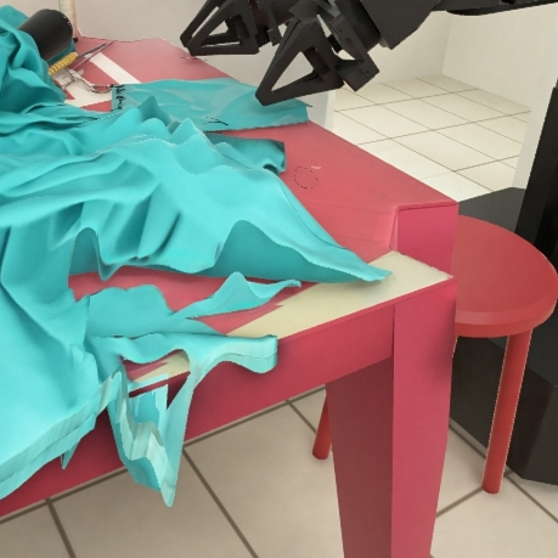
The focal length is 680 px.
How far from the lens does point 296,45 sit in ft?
1.954

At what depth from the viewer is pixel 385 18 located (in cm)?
58.1

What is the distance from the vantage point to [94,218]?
38.9cm

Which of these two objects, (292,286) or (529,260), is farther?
(529,260)

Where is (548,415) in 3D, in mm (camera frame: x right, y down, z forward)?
(429, 216, 1082)

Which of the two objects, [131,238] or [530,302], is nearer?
[131,238]

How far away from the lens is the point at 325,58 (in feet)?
1.979

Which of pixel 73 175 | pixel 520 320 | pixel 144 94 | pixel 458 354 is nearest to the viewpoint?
pixel 73 175

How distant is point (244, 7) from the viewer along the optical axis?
74.8cm

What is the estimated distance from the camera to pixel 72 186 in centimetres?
41.8

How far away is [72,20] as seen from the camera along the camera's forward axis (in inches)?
32.16

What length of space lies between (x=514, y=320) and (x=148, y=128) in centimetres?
55.3

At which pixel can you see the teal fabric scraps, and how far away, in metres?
(153,437), 0.305 metres

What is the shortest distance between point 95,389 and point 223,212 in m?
0.138

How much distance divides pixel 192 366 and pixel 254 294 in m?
0.068

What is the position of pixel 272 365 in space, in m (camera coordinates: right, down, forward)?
(-0.003, 0.044, 0.348)

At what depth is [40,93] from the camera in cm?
59.5

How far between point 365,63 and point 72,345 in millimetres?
382
